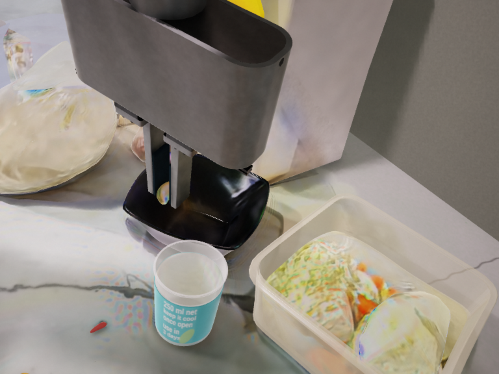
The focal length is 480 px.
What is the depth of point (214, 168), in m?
0.60
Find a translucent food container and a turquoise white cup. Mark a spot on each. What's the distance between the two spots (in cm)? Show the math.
Translucent food container: at (324, 356), depth: about 42.6 cm
Turquoise white cup: at (182, 269), depth: about 48.0 cm
Difference in the image plane: about 15.0 cm
Depth difference = 48.0 - 42.6 = 5.4 cm
Total distance = sqrt(difference in the image plane^2 + depth difference^2) = sqrt(15.0^2 + 5.4^2) = 15.9 cm
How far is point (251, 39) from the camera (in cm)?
27.3
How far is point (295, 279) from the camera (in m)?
0.47
